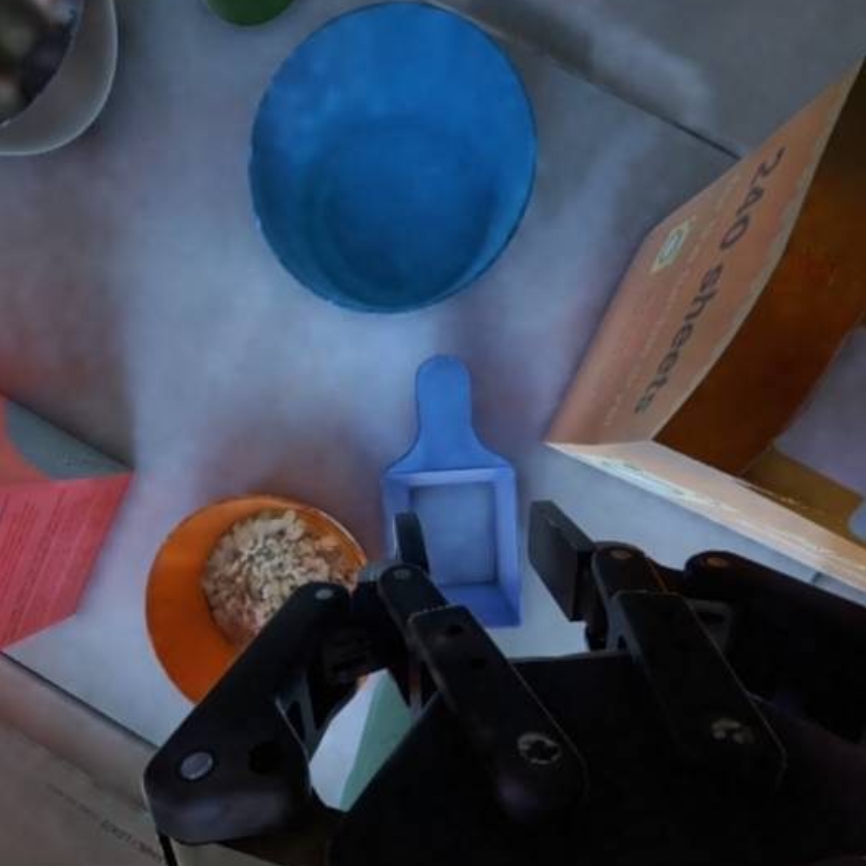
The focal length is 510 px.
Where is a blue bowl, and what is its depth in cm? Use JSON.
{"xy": [371, 187], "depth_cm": 25.5}
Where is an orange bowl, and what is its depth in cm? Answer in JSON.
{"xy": [178, 564], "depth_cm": 26.6}
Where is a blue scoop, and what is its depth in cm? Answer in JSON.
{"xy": [446, 386], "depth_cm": 23.0}
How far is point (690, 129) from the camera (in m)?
0.241
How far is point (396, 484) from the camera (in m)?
0.257
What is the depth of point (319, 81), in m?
0.223
